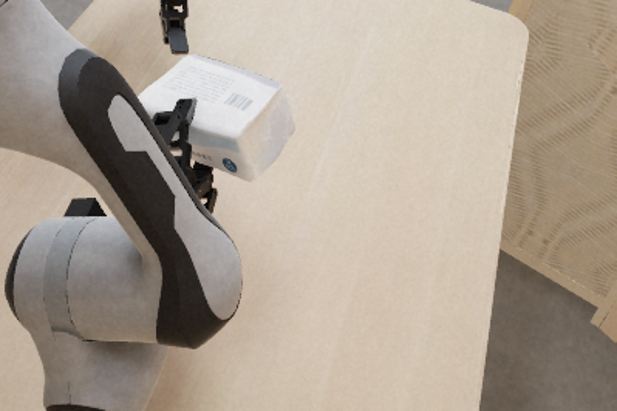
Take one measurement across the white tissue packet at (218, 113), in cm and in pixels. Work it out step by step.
Physical size: about 16.9 cm
Endpoints: (148, 86), (287, 141)
Size in the image = sqrt((287 - 148)^2 + (141 - 86)^2) = 149 px
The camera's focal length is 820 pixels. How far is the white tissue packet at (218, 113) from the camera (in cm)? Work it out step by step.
Distance = focal length * physical size / size in the image = 820 * 16.9 / 149 = 93.0 cm
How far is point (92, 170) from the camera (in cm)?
52.4
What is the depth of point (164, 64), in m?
1.216
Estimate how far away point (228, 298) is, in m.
0.613
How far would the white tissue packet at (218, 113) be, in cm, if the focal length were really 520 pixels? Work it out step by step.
Distance = focal length * physical size / size in the image = 520 * 16.9 / 149 = 59.0 cm
